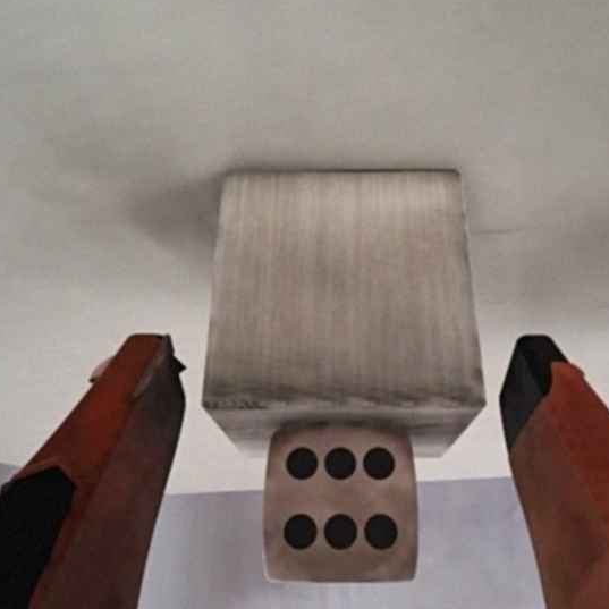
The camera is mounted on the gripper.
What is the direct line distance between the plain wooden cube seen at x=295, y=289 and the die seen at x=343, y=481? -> 3.5 cm
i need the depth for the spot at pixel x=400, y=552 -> 9.3 cm
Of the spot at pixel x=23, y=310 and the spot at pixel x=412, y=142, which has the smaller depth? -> the spot at pixel x=412, y=142
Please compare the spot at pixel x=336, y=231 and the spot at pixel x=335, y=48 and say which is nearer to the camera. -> the spot at pixel x=335, y=48
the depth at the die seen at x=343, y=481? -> 9.8 cm
